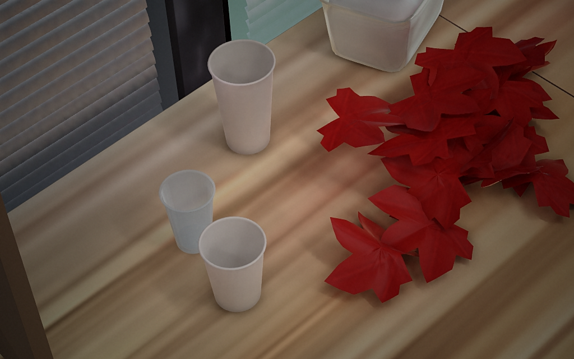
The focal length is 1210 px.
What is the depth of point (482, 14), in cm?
158.2
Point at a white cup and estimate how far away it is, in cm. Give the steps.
Position in the image: (237, 79)
Opposite edges: (235, 39), (263, 149)
Span in the image = sqrt((263 - 235)^2 + (149 - 39)^2) = 114 px
Real span: about 13.6 cm
Distance = focal length * real span / span in the image = 1210 * 13.6 / 114 = 144.4 cm
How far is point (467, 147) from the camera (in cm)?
134.5
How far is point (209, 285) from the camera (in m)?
1.302
